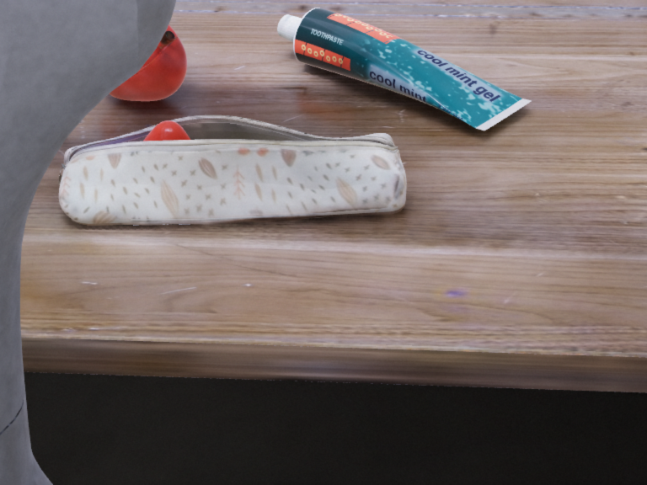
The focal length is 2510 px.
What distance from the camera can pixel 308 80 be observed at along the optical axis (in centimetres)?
169.1

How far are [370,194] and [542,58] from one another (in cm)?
25.7

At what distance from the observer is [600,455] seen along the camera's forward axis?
284.6cm

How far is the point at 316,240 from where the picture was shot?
58.81 inches

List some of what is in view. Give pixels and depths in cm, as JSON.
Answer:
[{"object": "teal toothpaste tube", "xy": [321, 45], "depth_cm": 167.6}, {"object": "white pen bag", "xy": [214, 158], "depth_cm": 150.3}]

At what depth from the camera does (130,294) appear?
144.1 cm

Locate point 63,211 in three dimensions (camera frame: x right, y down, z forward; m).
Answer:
(-0.159, -0.019, 1.531)

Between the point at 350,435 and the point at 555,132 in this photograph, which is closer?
the point at 555,132

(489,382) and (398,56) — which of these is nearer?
(489,382)

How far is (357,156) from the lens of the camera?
4.999 ft

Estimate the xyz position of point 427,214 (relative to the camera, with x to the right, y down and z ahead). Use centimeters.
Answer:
(6.3, -1.7, 152.1)

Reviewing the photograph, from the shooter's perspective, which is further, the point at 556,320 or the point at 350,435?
the point at 350,435

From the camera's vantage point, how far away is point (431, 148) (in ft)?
5.244

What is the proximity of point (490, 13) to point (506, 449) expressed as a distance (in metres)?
1.149

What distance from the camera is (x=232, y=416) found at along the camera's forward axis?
293.0 cm

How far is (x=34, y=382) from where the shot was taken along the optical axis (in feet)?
9.852

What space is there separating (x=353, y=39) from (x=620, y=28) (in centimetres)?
21.2

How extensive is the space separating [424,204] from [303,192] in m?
0.078
